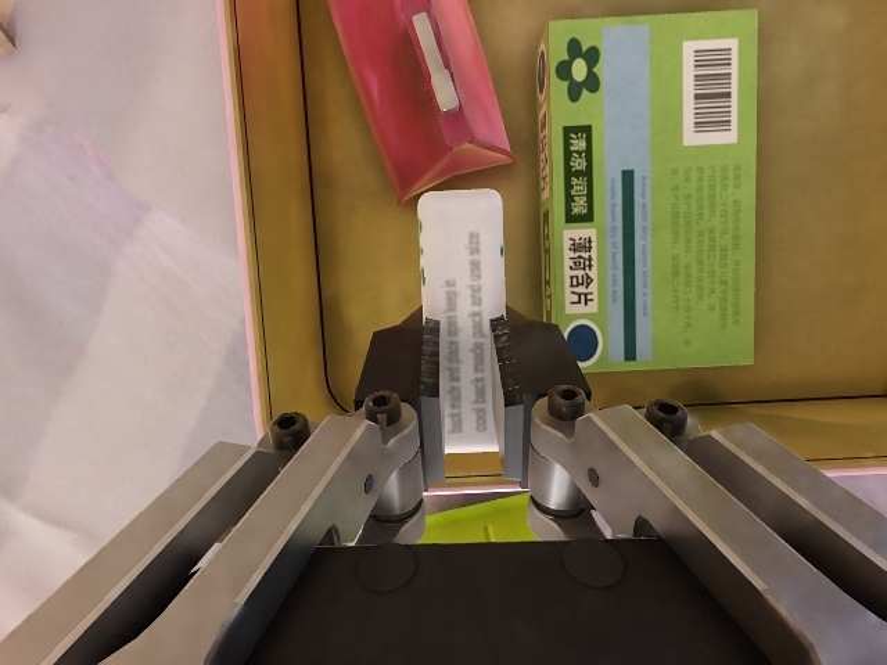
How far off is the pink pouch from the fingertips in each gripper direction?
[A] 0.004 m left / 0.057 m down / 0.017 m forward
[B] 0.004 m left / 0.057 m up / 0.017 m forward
[B] 0.004 m left / 0.057 m up / 0.017 m forward
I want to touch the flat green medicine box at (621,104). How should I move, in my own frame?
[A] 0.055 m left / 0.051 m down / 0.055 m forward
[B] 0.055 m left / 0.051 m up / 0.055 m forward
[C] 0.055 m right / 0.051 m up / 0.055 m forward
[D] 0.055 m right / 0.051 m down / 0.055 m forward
[C] 0.055 m right / 0.051 m up / 0.055 m forward
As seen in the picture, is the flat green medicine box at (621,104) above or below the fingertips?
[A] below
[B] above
[B] above
